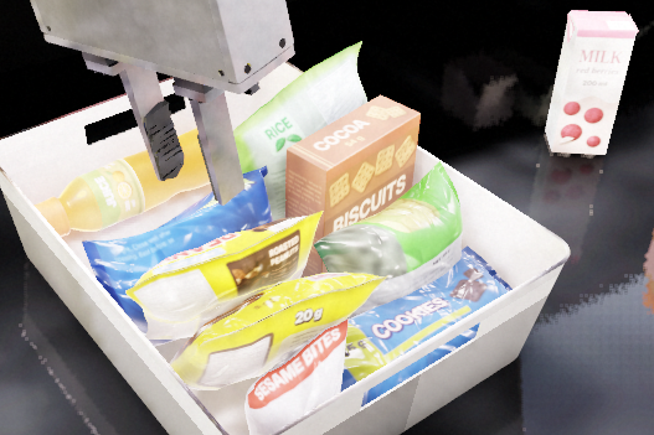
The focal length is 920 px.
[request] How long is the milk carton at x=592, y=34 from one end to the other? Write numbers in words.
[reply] One hundred twenty-five millimetres
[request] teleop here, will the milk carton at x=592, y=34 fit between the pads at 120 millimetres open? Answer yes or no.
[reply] Yes
